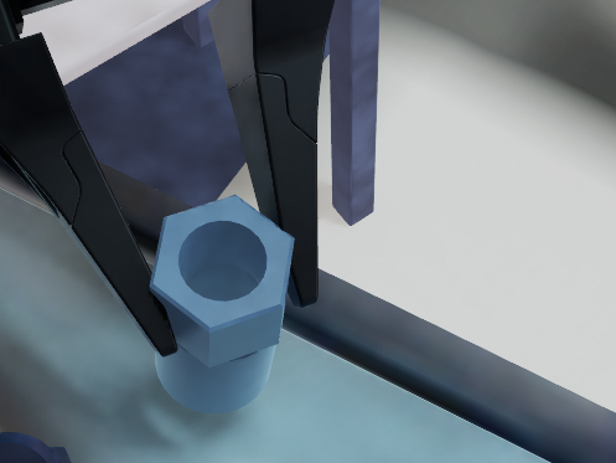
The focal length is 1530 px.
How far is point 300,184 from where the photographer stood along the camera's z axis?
0.323 meters

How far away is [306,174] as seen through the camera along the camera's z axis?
323mm

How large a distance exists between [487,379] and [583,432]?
0.027 meters

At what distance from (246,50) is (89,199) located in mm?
46

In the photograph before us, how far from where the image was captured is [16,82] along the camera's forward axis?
0.976ft

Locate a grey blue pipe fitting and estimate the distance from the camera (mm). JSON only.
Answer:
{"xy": [231, 350], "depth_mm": 327}

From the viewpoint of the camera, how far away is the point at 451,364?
15.65 inches

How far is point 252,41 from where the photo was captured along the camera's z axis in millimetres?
314

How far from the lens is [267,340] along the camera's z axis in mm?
330

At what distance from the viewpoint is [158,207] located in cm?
41.7

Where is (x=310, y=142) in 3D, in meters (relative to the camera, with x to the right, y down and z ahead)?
(0.001, -0.019, 0.323)

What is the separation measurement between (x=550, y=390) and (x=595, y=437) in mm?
16

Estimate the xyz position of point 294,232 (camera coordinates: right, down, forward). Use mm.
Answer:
(-3, 0, 325)

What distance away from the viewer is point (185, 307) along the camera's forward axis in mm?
315

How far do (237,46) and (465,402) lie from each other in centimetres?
11.8
